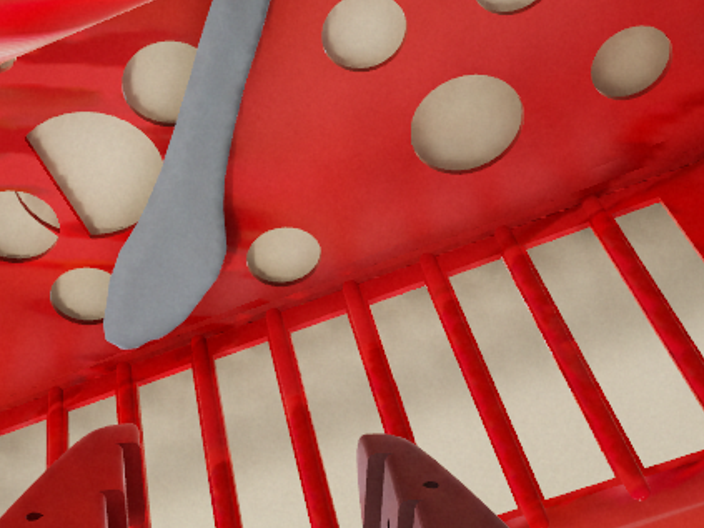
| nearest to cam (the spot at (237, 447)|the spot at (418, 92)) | spot at (418, 92) |
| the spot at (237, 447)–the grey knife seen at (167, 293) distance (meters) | 0.053 |
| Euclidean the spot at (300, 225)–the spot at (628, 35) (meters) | 0.065 |
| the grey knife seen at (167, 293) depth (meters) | 0.189 |
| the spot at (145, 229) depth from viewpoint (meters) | 0.181 |
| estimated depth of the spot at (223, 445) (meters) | 0.184 |
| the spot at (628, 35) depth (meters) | 0.179 |
